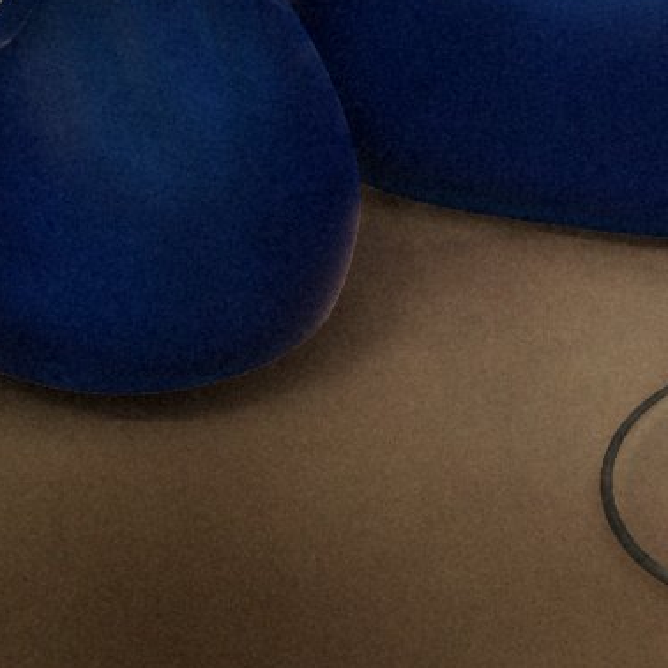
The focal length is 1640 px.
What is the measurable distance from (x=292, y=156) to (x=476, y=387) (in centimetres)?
8.9

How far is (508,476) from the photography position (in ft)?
1.441

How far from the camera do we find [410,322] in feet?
1.615

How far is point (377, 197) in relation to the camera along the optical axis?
21.58 inches

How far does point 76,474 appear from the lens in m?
0.431

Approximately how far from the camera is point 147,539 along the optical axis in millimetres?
413

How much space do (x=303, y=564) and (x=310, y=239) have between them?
0.285ft

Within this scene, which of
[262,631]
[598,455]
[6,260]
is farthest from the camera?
[598,455]

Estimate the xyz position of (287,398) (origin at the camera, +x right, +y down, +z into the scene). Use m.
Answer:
(-0.013, 0.018, 0.461)

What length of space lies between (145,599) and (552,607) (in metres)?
0.099

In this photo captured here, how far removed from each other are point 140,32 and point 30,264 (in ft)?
0.212

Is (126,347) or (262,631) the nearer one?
(262,631)

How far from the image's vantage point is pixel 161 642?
0.387 metres

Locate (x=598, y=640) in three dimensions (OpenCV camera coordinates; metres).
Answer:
(0.063, 0.074, 0.393)

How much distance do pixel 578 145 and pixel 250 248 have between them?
0.439 ft

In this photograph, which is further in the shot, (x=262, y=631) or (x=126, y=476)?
(x=126, y=476)

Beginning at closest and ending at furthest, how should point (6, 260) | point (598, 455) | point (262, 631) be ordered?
point (262, 631), point (6, 260), point (598, 455)

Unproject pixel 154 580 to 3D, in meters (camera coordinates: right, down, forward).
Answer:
(-0.044, 0.060, 0.402)

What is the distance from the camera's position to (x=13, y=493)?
424 mm

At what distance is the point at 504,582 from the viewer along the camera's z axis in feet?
1.337

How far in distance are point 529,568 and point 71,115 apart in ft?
0.529

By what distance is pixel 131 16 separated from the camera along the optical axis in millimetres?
415
